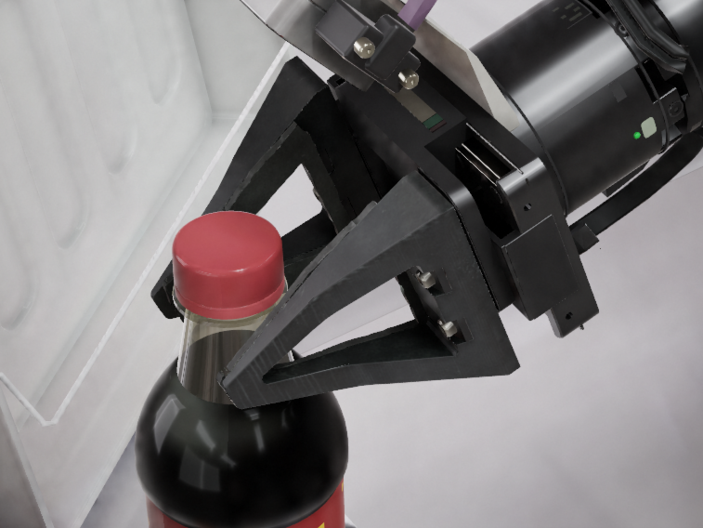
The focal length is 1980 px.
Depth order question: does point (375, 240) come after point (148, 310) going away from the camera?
nope
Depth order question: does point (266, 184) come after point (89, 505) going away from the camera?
nope
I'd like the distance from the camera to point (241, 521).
The picture puts point (241, 521) at a depth of 56.9 centimetres.
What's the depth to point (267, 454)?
Looking through the camera, point (267, 454) is about 56.4 centimetres away.
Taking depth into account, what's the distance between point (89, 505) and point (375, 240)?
Between point (89, 505) and point (375, 240), the distance is 41.6 centimetres.
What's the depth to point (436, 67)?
From the look of it, point (436, 67) is 56.3 centimetres from the camera.
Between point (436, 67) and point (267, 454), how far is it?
The 3D distance between point (267, 454) and point (436, 67) comes to 12.0 centimetres.
